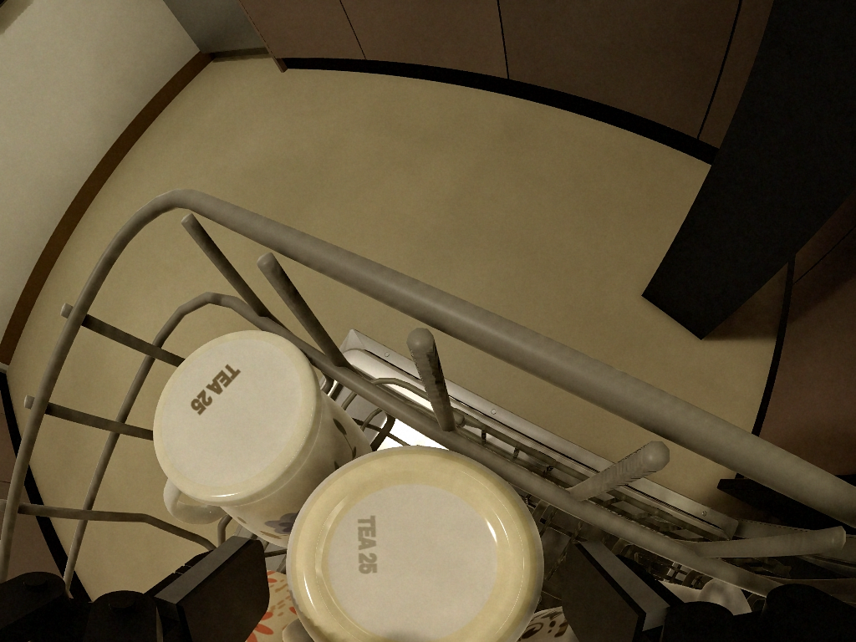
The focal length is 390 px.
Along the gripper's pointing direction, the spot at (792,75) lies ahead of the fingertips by 2.4 inches.
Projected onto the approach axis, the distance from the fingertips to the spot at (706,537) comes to 6.8 inches.
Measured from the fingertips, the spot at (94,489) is 5.8 inches away.
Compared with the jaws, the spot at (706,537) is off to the right.
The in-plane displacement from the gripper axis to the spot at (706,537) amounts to 9.5 inches right and 3.9 inches down.
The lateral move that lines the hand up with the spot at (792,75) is 11.9 inches right.
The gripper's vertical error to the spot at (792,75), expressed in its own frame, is 10.8 inches up.
